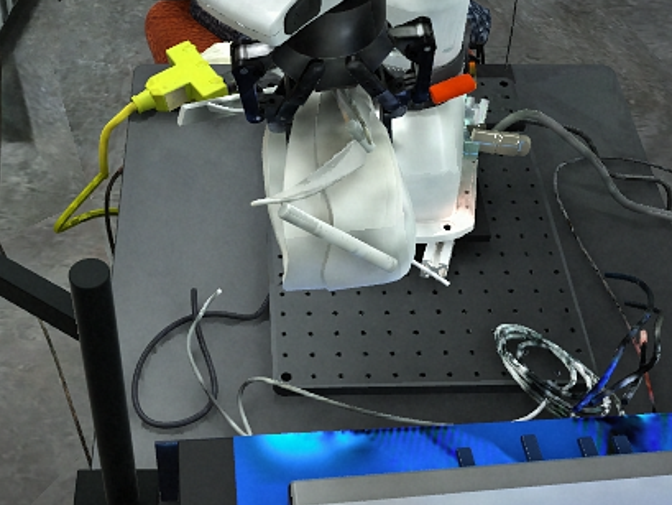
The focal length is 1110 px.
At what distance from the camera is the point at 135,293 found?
1107mm

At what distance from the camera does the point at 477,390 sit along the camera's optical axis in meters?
1.05

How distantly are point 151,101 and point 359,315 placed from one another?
15.28 inches

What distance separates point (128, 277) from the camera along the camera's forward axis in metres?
1.12

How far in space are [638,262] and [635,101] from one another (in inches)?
59.77

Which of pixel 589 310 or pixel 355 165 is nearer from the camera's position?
pixel 355 165

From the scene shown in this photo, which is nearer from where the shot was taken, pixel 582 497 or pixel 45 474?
pixel 582 497

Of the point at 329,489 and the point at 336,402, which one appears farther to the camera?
the point at 336,402

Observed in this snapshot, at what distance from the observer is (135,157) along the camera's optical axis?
124.6 cm

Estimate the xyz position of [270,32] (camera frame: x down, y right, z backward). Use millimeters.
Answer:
(-127, -38, -640)

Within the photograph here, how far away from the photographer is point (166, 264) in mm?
1137

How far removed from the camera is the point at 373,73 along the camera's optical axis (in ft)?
2.53

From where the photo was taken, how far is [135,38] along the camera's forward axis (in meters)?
2.66

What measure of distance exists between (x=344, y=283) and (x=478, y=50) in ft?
2.29

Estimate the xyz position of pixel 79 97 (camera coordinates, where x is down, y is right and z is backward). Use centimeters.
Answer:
(-35.0, -58.0, -249.1)

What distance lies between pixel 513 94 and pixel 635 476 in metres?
0.60

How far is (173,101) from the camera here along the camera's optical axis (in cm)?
129.0
